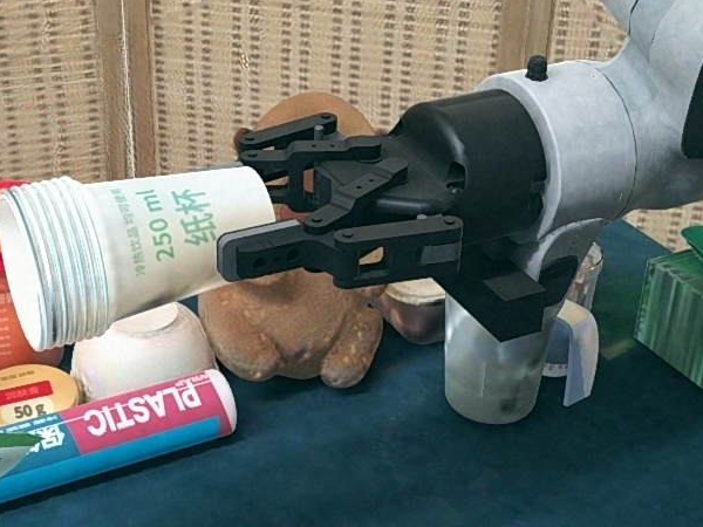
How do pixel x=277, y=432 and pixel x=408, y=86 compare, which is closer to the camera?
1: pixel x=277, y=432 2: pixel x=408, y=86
1
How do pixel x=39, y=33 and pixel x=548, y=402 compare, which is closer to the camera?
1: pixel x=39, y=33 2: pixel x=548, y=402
2
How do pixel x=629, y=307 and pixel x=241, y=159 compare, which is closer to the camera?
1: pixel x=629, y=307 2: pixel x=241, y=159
2
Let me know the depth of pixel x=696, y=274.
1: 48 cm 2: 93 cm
2
